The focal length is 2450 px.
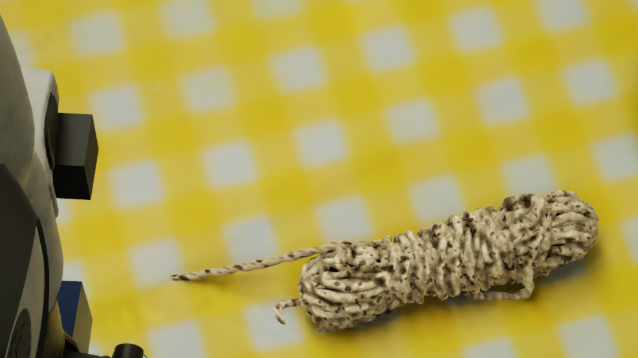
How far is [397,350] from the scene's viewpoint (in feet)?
4.349

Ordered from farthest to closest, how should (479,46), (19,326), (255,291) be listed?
(479,46), (255,291), (19,326)

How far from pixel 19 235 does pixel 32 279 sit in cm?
2.1

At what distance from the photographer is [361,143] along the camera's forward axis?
1.400m

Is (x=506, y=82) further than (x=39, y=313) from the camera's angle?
Yes

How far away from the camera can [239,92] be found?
55.98 inches

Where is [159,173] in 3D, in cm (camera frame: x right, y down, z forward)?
(-9.0, -0.3, 139.2)

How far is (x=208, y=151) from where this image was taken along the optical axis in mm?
1400

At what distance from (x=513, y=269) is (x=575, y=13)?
0.662 feet

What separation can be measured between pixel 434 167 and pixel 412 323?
4.05 inches

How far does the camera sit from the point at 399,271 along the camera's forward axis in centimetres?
131.3

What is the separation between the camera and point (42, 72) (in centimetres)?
96.9

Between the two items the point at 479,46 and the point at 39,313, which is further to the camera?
the point at 479,46

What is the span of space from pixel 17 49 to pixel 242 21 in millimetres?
133

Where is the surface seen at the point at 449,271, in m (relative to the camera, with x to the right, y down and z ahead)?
(0.070, 0.050, 1.314)

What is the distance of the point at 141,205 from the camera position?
4.528 ft

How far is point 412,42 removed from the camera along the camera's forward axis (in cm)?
143.9

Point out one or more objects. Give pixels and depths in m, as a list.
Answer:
- speckled rope (417, 271): 1.309 m
